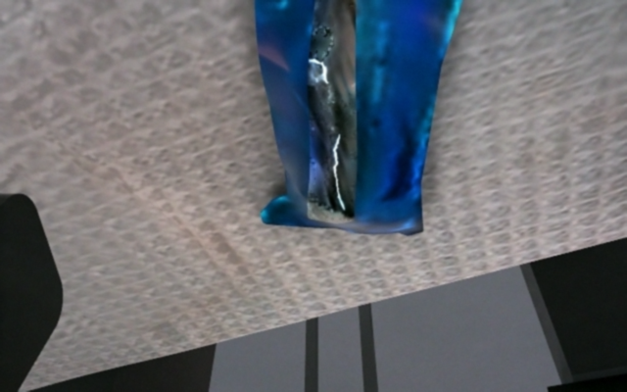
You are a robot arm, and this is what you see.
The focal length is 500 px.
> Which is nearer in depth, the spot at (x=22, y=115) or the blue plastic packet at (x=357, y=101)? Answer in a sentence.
Of the two, the spot at (x=22, y=115) and the blue plastic packet at (x=357, y=101), the one nearest the camera is the blue plastic packet at (x=357, y=101).
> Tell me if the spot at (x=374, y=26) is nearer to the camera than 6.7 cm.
no
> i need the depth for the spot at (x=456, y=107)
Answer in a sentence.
The camera sees the spot at (x=456, y=107) at a depth of 16.5 cm.
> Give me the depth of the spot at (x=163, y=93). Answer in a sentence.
From the lens, the spot at (x=163, y=93) is about 16.2 cm away.
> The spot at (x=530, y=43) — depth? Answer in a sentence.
In this image, the depth of the spot at (x=530, y=43) is roughly 14.9 cm.
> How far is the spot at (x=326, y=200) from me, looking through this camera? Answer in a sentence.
The spot at (x=326, y=200) has a depth from the camera of 15.2 cm.
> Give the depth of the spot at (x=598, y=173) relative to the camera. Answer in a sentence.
Along the camera's viewing axis, the spot at (x=598, y=173) is 18.4 cm out.
